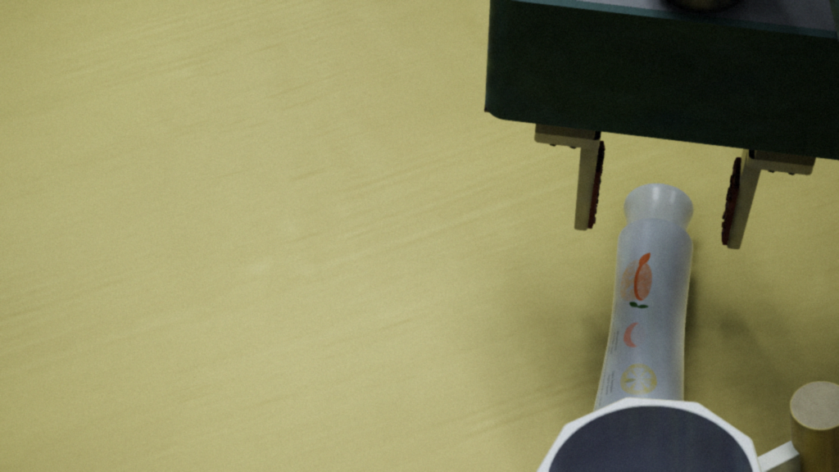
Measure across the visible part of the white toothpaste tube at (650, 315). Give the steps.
Actual size ~ 3.2 cm
Edge pixels: (611, 313), (685, 318)
Apparent size = sqrt((685 - 611)**2 + (318 - 313)**2) = 74 px
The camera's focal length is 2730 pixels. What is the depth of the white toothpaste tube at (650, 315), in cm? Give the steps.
Distance = focal length * actual size / apparent size = 2730 * 3.2 / 74 = 118.1 cm
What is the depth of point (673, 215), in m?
1.185
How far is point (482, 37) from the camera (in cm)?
131.5
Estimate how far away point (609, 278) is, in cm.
120.0
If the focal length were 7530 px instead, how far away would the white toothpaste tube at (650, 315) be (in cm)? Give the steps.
Distance = focal length * actual size / apparent size = 7530 * 3.2 / 74 = 325.6 cm
